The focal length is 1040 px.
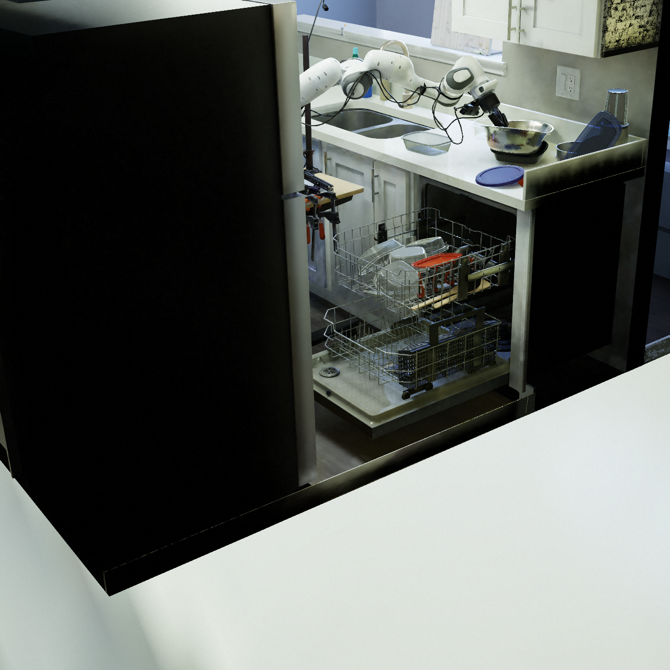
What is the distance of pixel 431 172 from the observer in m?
4.16

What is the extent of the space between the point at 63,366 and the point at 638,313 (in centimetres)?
246.4

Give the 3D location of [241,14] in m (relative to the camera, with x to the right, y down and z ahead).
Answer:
(-0.263, -0.895, 2.919)

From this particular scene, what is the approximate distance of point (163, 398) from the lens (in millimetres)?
3172

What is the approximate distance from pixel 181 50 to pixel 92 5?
439mm

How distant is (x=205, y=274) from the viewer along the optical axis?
3123 mm

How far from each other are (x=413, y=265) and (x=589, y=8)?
1.12m

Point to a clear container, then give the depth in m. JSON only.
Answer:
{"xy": [429, 138], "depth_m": 4.455}

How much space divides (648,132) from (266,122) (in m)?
1.72

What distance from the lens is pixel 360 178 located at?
462.2 cm

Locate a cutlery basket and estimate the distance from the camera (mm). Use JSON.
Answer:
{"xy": [479, 325], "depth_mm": 4022}

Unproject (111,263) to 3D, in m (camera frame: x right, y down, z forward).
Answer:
(-0.625, -0.201, 2.917)

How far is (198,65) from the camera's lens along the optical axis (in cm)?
288.8

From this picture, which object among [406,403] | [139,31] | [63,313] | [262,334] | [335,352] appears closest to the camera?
[139,31]

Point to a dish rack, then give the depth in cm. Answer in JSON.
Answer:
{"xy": [398, 324], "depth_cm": 445.8}

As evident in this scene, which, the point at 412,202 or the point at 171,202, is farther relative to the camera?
the point at 412,202

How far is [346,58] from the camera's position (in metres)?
5.52

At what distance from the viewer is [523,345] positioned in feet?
13.24

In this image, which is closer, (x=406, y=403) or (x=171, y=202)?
(x=171, y=202)

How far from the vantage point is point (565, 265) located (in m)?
4.13

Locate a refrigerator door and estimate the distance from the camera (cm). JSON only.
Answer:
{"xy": [280, 38], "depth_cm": 300.0}
